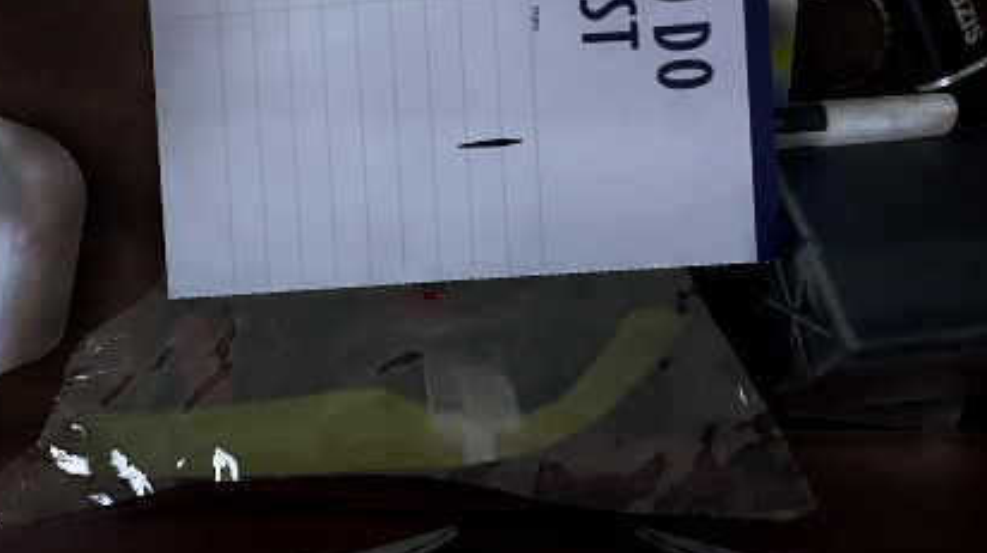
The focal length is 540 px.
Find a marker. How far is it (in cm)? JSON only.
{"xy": [923, 118], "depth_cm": 11.3}
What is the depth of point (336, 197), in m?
0.113
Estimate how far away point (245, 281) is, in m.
0.113
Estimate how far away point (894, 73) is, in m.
0.122
